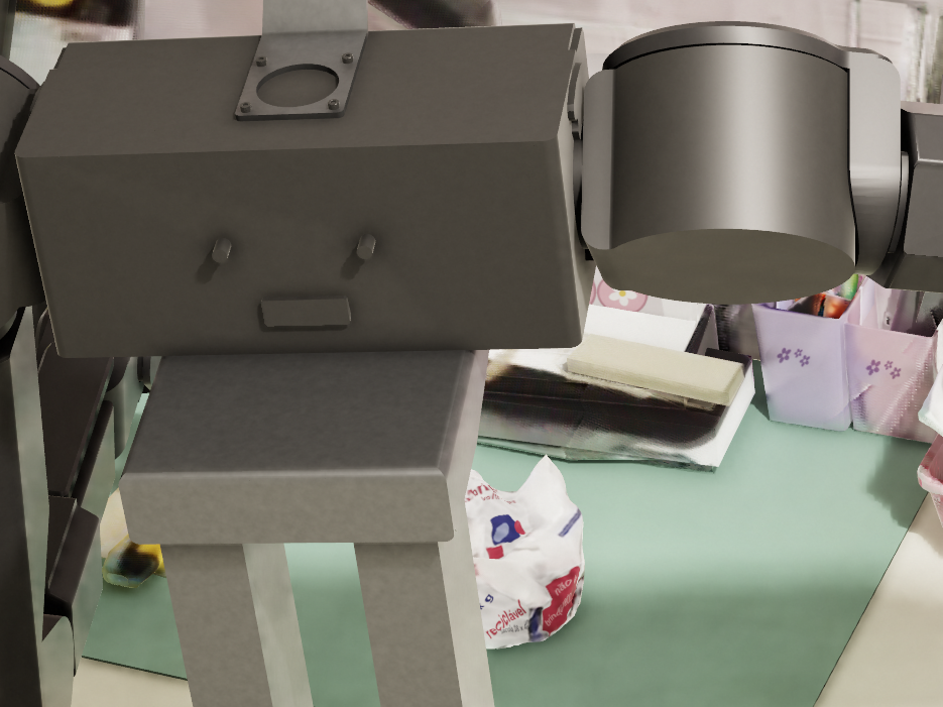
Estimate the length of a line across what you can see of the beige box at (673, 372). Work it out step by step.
True span ≈ 12.4 cm
Edges: (571, 352), (741, 386)
Span in the image = √((741 - 571)² + (386 - 352)²) = 173 px
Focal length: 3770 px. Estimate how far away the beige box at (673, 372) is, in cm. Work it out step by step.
Depth = focal length · true span / span in the image = 3770 · 12.4 / 173 = 270.2 cm
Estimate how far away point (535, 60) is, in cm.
179.3
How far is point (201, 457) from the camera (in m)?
1.76
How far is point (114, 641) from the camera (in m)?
2.53
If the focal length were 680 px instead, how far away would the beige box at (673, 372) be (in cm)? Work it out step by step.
Depth = focal length · true span / span in the image = 680 · 12.4 / 173 = 48.7 cm
